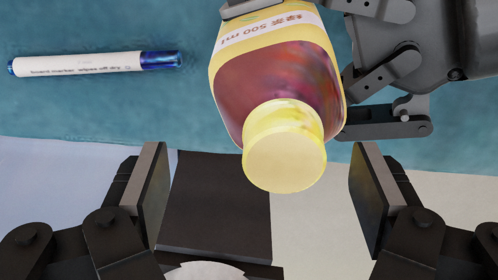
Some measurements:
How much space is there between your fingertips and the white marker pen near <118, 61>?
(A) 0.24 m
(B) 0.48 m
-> (A) 0.24 m
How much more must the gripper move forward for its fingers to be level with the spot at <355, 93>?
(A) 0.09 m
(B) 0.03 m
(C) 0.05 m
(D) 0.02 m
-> (A) 0.09 m
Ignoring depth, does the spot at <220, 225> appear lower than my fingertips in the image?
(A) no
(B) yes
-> (B) yes
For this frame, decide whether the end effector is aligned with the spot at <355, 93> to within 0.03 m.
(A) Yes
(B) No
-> (B) No
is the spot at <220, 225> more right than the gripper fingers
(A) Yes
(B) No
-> (B) No
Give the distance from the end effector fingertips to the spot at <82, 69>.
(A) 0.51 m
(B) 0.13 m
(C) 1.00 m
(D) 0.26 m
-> (D) 0.26 m
